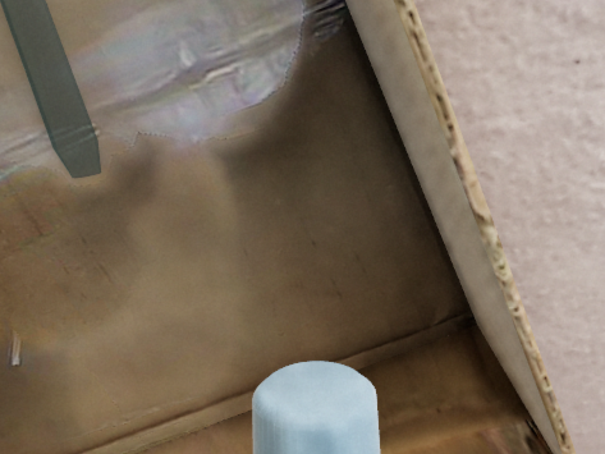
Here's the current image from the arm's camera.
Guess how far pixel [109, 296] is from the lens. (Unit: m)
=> Approximately 0.189 m.
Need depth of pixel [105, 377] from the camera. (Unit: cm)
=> Approximately 20.1 cm.
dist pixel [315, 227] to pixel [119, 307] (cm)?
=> Approximately 5.6 cm.
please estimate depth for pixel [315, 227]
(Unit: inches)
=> Approximately 7.1 in.
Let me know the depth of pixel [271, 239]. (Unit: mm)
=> Approximately 182 mm.
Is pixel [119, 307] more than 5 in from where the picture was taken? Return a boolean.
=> True
